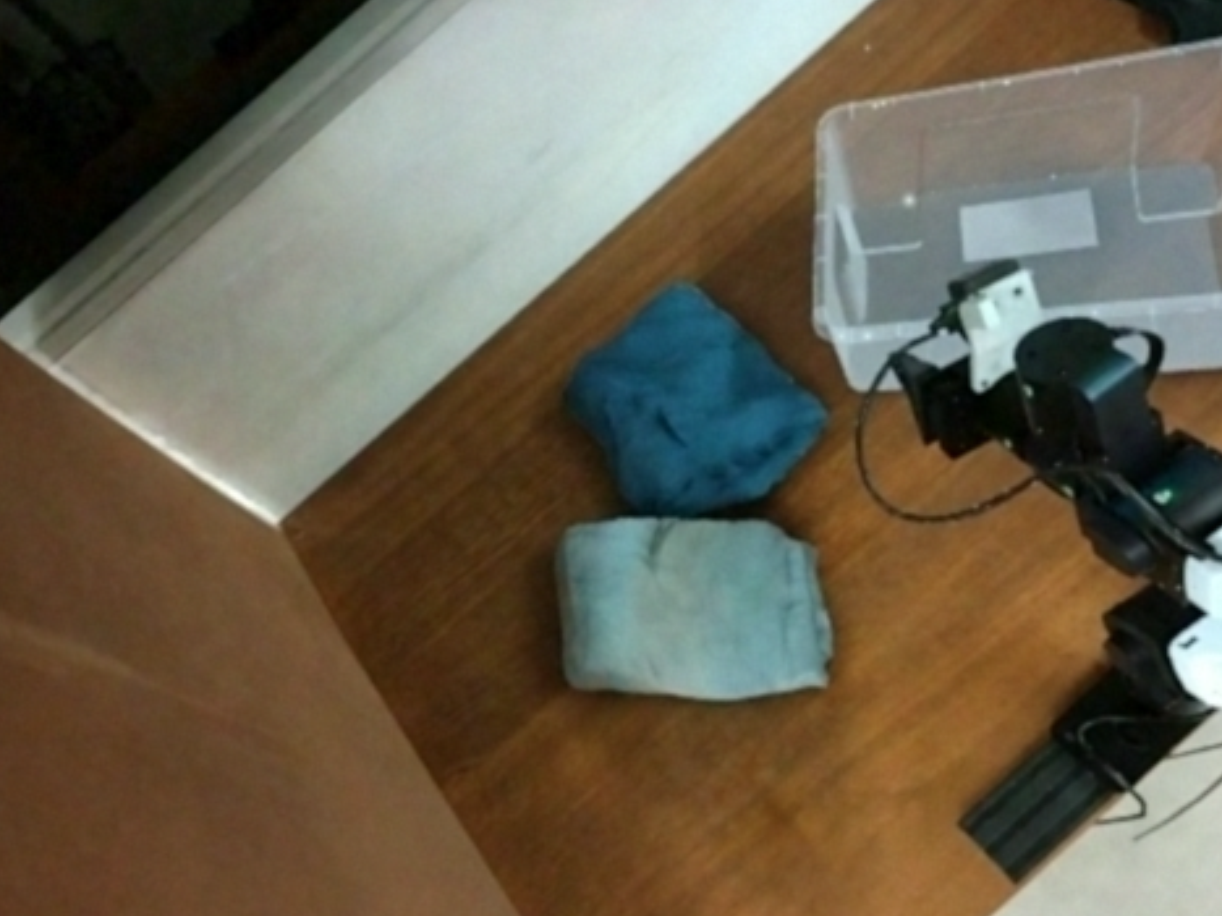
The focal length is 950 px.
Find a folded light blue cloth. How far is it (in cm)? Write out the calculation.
Pixel: (626, 637)
Endpoints: (560, 608), (823, 608)
Size in pixels = 823 − 560 = 263 px
Real size ≈ 24.8 cm
Distance = focal length × real size / size in pixels = 950 × 24.8 / 263 = 89.6 cm
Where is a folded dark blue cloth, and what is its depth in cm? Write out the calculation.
Pixel: (686, 440)
Endpoints: (615, 473), (763, 349)
Size in pixels = √((763 − 615)² + (473 − 349)²) = 193 px
Real size ≈ 20.1 cm
Distance = focal length × real size / size in pixels = 950 × 20.1 / 193 = 98.9 cm
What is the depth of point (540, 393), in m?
1.11
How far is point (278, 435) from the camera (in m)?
1.08
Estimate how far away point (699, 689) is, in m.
0.89
